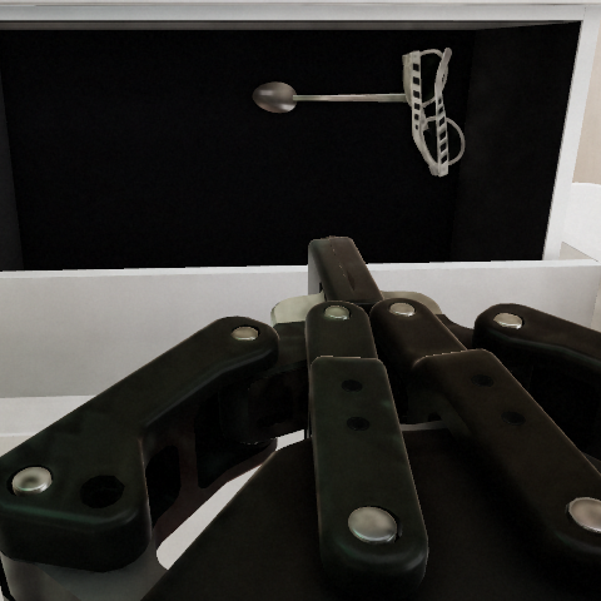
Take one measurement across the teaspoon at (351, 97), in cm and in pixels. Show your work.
True size ≈ 15.0 cm
Opposite edges: (253, 97), (405, 97)
Apparent size = 405 - 253 = 152 px
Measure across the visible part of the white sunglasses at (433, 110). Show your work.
True size ≈ 12.1 cm
Opposite edges: (424, 50), (443, 176)
Apparent size = sqrt((443 - 424)^2 + (176 - 50)^2) = 127 px
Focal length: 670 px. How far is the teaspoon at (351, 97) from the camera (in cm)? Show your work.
Depth = focal length * true size / apparent size = 670 * 15.0 / 152 = 66.1 cm
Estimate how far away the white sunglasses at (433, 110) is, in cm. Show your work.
Depth = focal length * true size / apparent size = 670 * 12.1 / 127 = 63.8 cm
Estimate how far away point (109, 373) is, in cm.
49.9
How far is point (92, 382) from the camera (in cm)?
50.1
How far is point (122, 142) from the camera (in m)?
0.671
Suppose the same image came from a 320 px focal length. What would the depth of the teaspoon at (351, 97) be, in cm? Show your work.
Depth = focal length * true size / apparent size = 320 * 15.0 / 152 = 31.6 cm
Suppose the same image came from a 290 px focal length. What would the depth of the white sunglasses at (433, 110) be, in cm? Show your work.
Depth = focal length * true size / apparent size = 290 * 12.1 / 127 = 27.6 cm
